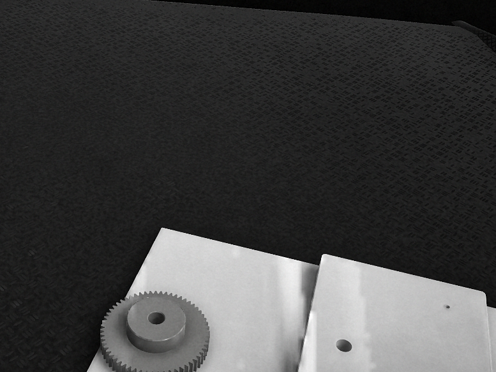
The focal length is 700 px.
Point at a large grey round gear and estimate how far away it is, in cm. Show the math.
Pixel: (167, 336)
Endpoints: (100, 338), (209, 338)
Span in the image = 209 - 100 = 109 px
Real span ≈ 6.2 cm
Depth = focal length × real span / span in the image = 700 × 6.2 / 109 = 39.8 cm
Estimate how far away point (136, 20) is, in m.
0.800
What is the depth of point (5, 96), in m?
0.636
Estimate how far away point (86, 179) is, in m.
0.544
